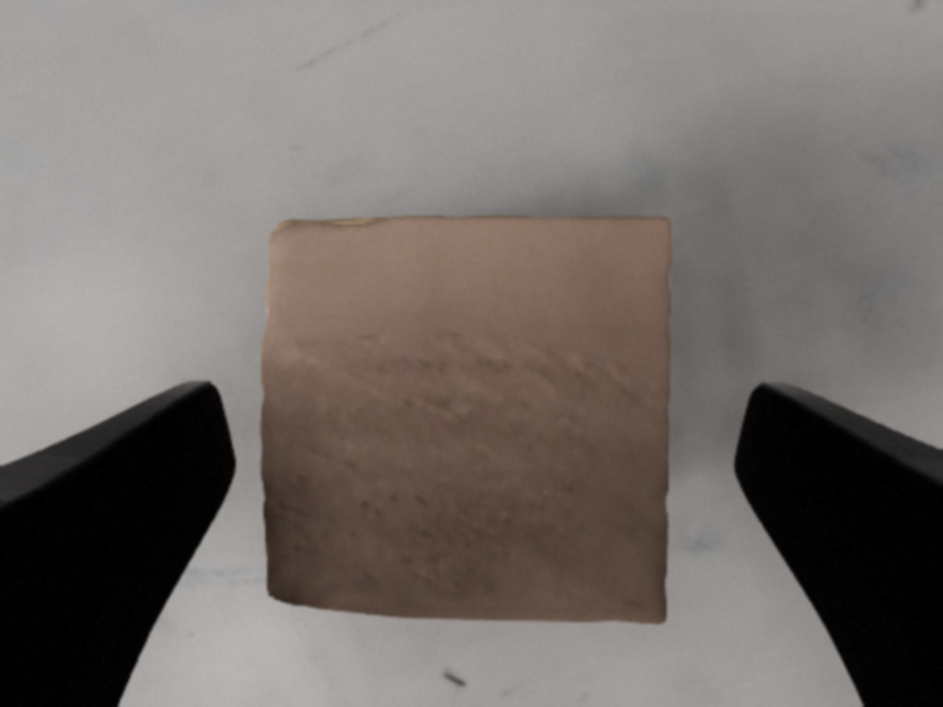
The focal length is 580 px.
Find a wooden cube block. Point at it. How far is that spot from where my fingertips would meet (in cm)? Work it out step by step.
Where the fingertips would meet: at (484, 424), depth ~ 11.3 cm
Wooden cube block: at (439, 352), depth ~ 8.3 cm
Forward = object depth - fingertip depth = 8.3 - 11.3 = -3.0 cm
Right of the fingertips ~ -0.7 cm
Down from the fingertips ~ -1.4 cm
Straight-line distance = sqrt(forward**2 + right**2 + down**2) = sqrt((-3.0)**2 + (-0.7)**2 + (-1.4)**2) = 3.4 cm
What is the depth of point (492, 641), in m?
0.14
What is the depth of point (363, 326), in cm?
8.3
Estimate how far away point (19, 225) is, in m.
0.15
